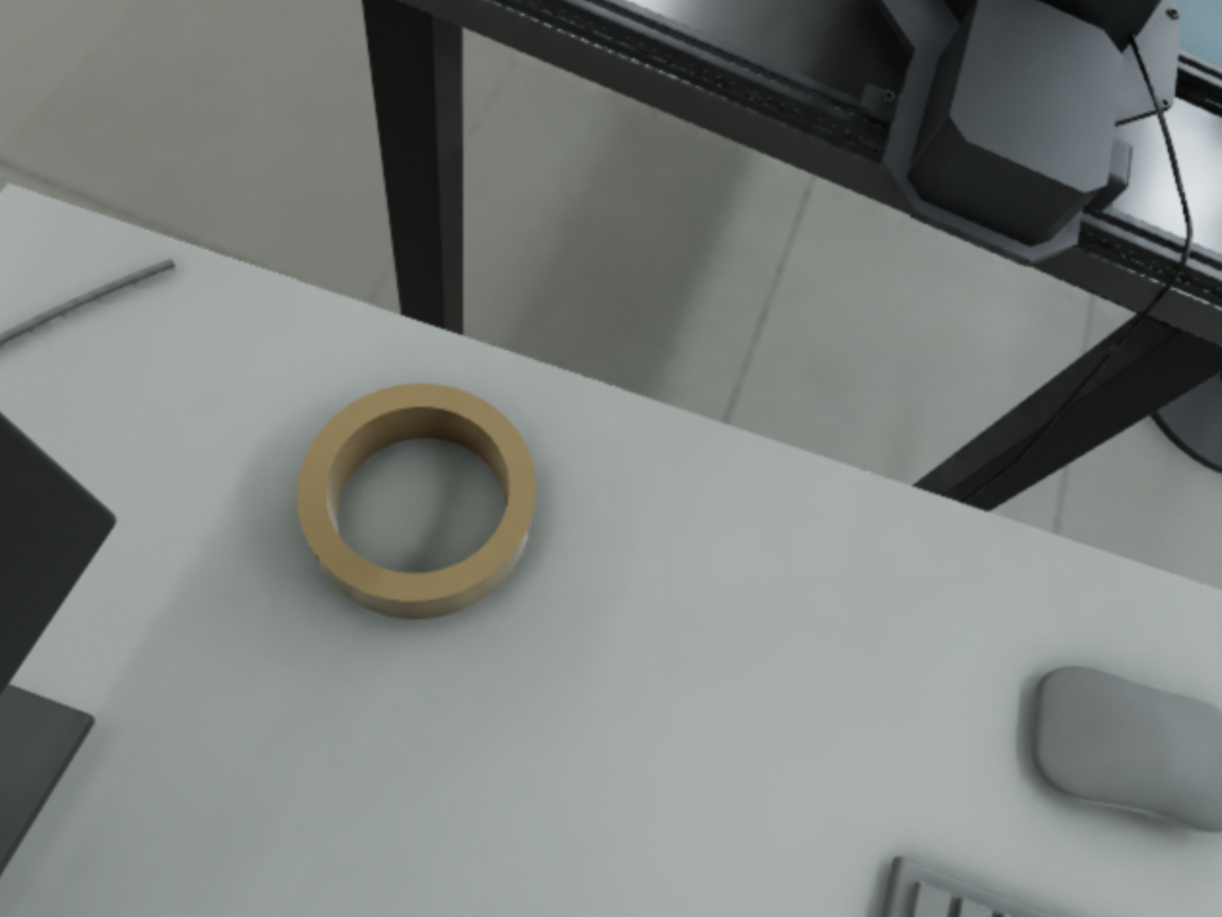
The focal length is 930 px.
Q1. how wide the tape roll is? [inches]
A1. 3.6 in

